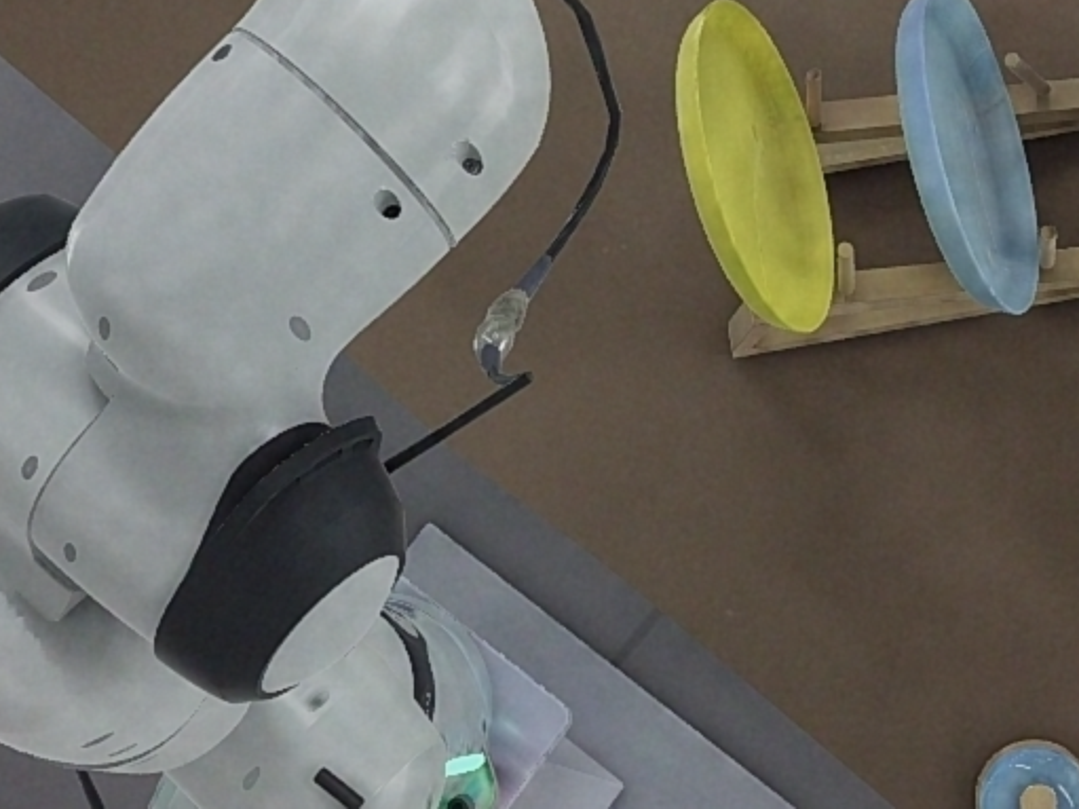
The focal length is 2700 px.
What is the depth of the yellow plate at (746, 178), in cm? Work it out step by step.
Actual size ≈ 17.9 cm
Opposite edges: (712, 2), (794, 331)
Size in pixels = √((794 − 712)² + (331 − 2)²) = 339 px
Distance = focal length × actual size ÷ size in pixels = 2700 × 17.9 ÷ 339 = 142.6 cm
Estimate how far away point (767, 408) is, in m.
1.556
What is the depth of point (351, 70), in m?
0.915
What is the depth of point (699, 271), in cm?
158.2
